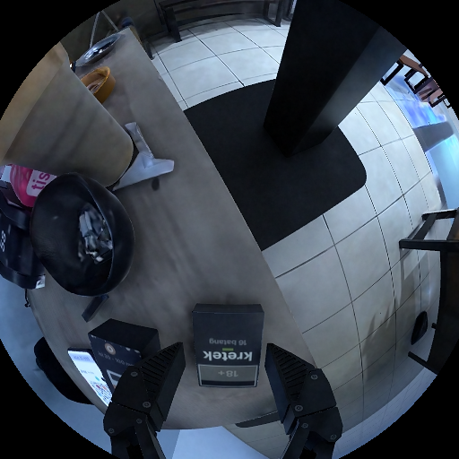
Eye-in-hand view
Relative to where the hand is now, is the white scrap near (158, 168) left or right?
left
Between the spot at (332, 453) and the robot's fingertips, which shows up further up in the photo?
The robot's fingertips
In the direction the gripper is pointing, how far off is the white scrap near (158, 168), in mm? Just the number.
6
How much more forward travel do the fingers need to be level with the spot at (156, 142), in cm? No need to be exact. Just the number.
1
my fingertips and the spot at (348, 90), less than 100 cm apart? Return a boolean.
True
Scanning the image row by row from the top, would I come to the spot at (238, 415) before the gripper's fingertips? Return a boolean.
False
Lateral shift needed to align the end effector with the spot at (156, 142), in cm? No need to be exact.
left by 7
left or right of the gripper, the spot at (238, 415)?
right
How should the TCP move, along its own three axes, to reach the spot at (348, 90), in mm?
right by 231, up by 375, forward by 63
